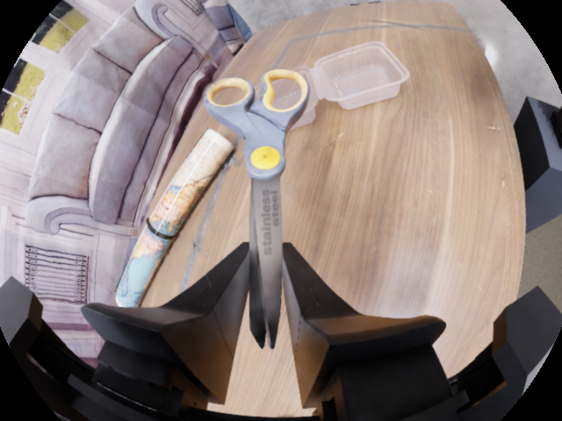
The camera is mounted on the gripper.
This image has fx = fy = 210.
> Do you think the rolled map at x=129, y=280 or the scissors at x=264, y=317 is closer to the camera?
the scissors
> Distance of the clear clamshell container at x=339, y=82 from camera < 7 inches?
no
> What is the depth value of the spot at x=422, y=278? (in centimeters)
17.3 centimeters
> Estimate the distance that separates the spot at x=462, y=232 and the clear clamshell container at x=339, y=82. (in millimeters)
308 millimeters
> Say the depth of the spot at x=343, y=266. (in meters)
0.221 meters
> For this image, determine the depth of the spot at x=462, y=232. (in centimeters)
16.3 centimeters
